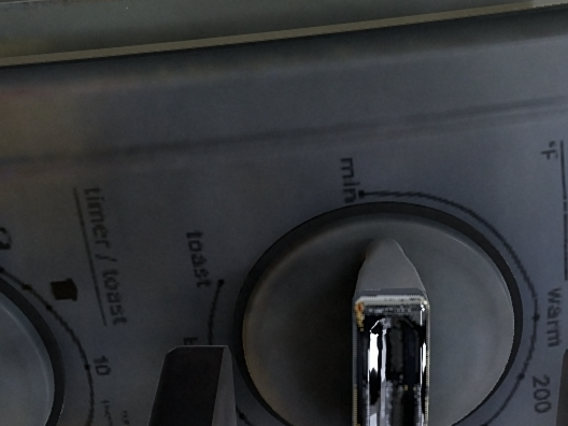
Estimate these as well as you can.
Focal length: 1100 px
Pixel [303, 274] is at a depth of 0.138 m.
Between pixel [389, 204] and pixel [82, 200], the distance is 0.038 m.
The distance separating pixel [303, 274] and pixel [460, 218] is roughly 0.021 m.
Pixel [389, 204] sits 0.136 m from the camera.
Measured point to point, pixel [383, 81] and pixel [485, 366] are 0.042 m apart.
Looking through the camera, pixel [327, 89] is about 0.129 m away.
